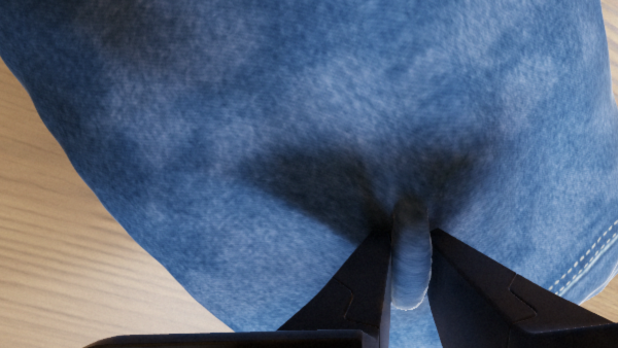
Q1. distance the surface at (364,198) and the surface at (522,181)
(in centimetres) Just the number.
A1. 6.3

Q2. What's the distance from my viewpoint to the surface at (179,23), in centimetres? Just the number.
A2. 9.6

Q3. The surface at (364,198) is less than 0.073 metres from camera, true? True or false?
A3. false

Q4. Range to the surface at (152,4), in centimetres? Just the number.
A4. 9.6

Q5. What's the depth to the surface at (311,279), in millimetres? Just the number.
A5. 119

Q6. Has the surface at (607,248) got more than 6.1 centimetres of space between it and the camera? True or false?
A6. true

